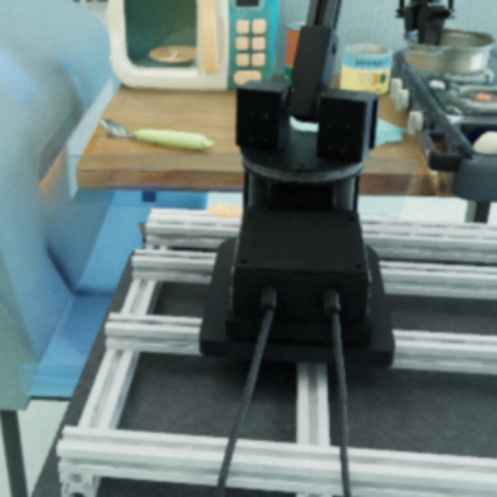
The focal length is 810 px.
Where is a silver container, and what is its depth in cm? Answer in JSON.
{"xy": [463, 52], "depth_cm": 86.2}
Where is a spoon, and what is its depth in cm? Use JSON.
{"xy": [152, 135], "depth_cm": 93.0}
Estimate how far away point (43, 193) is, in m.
0.979
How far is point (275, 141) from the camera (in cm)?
62.8
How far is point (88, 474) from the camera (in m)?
0.475
